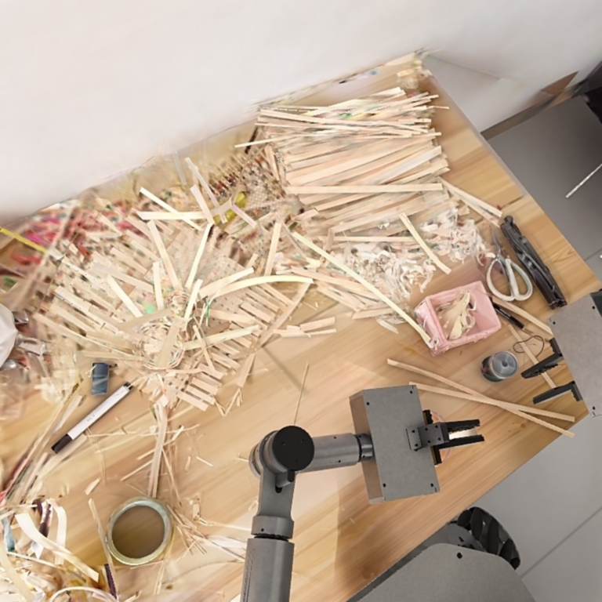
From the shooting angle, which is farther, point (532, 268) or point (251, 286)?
point (532, 268)

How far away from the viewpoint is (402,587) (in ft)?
4.78

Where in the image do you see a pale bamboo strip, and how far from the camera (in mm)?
(376, 291), 1176 mm

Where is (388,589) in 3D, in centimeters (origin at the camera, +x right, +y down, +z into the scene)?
(18.4, 60.5, 145.1)

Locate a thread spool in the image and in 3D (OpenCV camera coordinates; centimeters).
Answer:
[492, 371], at (32.4, 12.0, 116.7)

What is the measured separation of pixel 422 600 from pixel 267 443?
870 millimetres

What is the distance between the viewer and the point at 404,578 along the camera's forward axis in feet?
4.81

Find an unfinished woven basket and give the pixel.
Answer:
[199, 295]

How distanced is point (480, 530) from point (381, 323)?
0.76m

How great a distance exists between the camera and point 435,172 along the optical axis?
52.06 inches

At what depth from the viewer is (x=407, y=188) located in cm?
128.6

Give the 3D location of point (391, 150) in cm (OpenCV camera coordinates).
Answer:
(17.1, -28.3, 130.4)

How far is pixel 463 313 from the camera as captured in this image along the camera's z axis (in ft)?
3.77

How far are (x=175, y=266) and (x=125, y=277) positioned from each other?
4.86 inches

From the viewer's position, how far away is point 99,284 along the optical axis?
3.664 ft

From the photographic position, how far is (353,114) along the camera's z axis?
1302 mm

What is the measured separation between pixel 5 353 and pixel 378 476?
56.5cm

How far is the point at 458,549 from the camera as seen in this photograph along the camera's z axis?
4.945ft

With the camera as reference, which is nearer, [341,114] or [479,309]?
[479,309]

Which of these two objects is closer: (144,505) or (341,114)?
(144,505)
